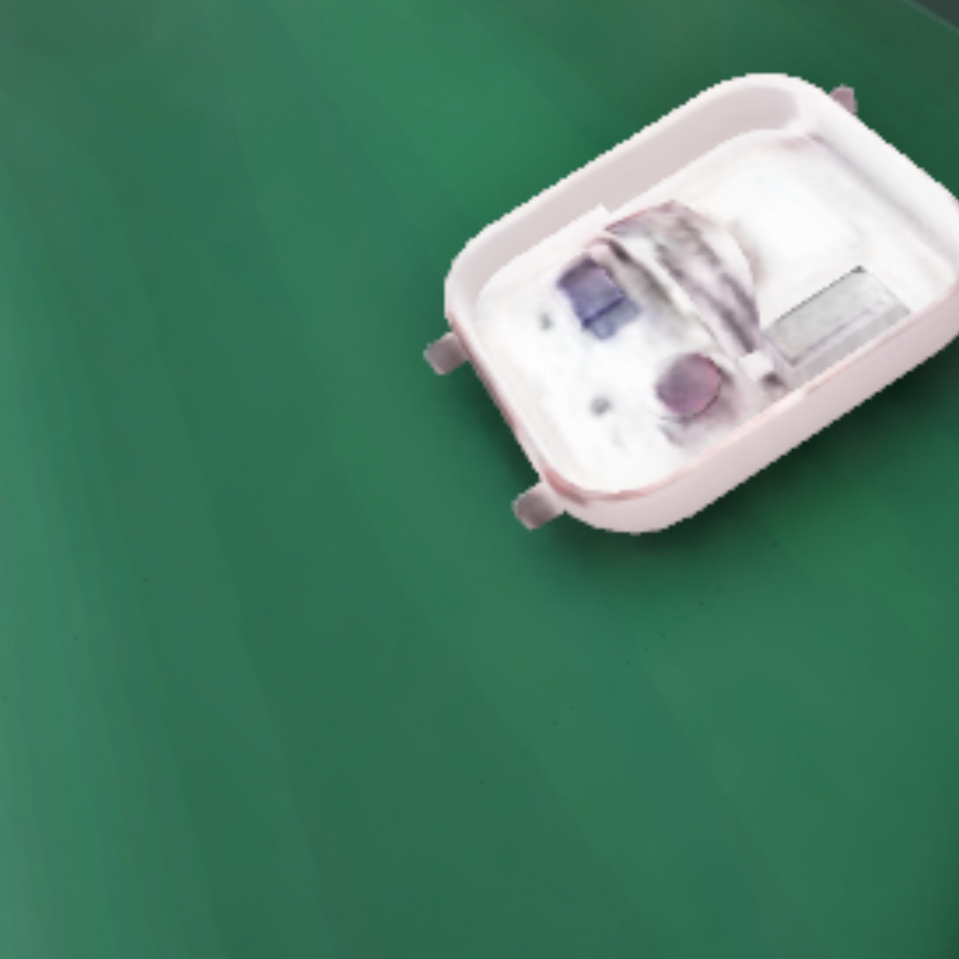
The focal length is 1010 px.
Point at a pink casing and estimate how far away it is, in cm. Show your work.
Location: (803, 239)
Endpoints: (507, 426), (906, 160)
Span in pixels = √((906 - 507)² + (426 - 160)²) = 480 px
Physical span ≈ 4.6 cm
Depth = focal length × physical span / span in pixels = 1010 × 4.6 / 480 = 9.7 cm
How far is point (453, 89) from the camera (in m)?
0.14
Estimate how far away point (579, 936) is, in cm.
7.6
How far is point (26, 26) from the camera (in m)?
0.18
